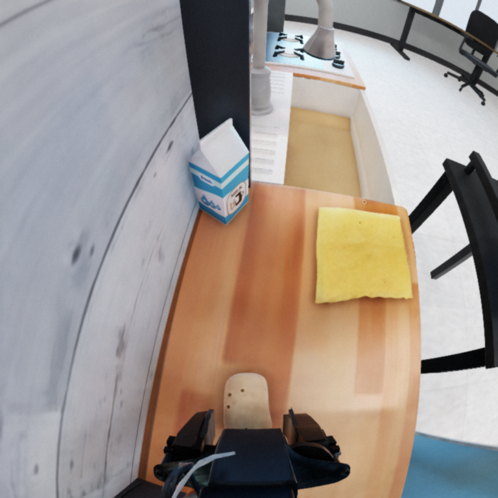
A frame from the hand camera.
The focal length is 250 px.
To center the gripper on the yellow cloth at (353,266), go left or right? Tell me briefly. Answer: right
Would lining up on the spot at pixel (372,267) mean heading right? Answer: Yes.
fingertips to the yellow cloth at (353,266), forward component along the tool axis only? Report lengths in inches. Tell me briefly. Answer: Roughly 3.0 inches ahead of the tips.
If I want the fingers aimed exactly at the spot at pixel (165,288), how do I shift them without going forward? Report lengths in inches. Tell me briefly. Answer: 2.9 inches left and 3.8 inches up.
Give the lateral move that would center the gripper on the spot at pixel (284,219). Report lengths in inches. Tell me briefly. Answer: Roughly 1.4 inches right for the spot at pixel (284,219).
Figure out if the end effector must move up or down in its own image frame to point at the yellow cloth at (353,266). Answer in a sentence. Answer: I'd say up.
If the end effector travels 2 inches straight along where it's pointed, does it stop short of the spot at pixel (284,219)? Answer: Yes.
